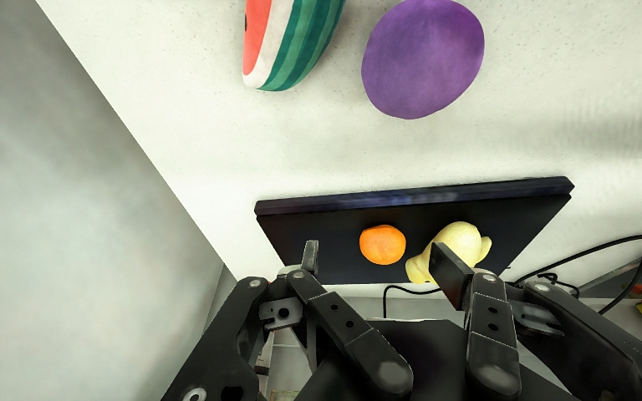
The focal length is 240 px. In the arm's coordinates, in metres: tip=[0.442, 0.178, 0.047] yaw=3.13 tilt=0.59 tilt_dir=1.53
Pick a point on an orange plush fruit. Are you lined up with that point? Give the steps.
Orange plush fruit: at (386, 238)
Spot straight below the gripper: (359, 143)
Offset right in the image: about 0.037 m
Offset up in the image: about -0.094 m
Image right, in the arm's axes = (cos(yaw), sin(yaw)) = (cos(3.13), sin(3.13)) = (-1.000, 0.012)
Image up, in the arm's axes = (-sin(yaw), cos(yaw)) = (-0.012, -1.000)
Move = offset right * image right + offset up * image up = 0.037 * (-1.000, 0.012) + (-0.094) * (-0.012, -1.000) = (-0.036, 0.094) m
Goal = tip + move = (0.442, 0.178) + (-0.036, 0.094) = (0.406, 0.272) m
Distance to move = sqrt((-0.036)^2 + 0.094^2) = 0.101 m
Lined up (within 0.02 m)? 0.101 >= 0.02, so no
